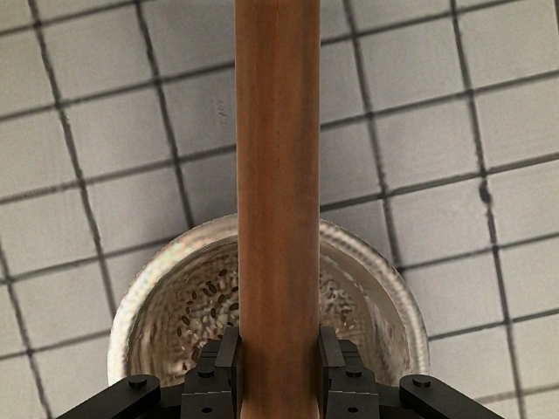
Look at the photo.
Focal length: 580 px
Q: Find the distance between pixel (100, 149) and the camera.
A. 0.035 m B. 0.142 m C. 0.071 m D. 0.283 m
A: D. 0.283 m
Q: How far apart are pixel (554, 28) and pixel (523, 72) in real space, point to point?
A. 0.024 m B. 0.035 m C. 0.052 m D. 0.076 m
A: A. 0.024 m
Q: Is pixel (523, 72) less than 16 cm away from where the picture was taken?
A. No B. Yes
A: A. No
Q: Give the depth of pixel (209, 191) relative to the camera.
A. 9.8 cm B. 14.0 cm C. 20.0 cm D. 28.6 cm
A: D. 28.6 cm
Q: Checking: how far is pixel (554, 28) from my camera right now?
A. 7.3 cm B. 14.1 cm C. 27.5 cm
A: C. 27.5 cm
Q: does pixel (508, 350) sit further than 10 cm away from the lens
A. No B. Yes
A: B. Yes
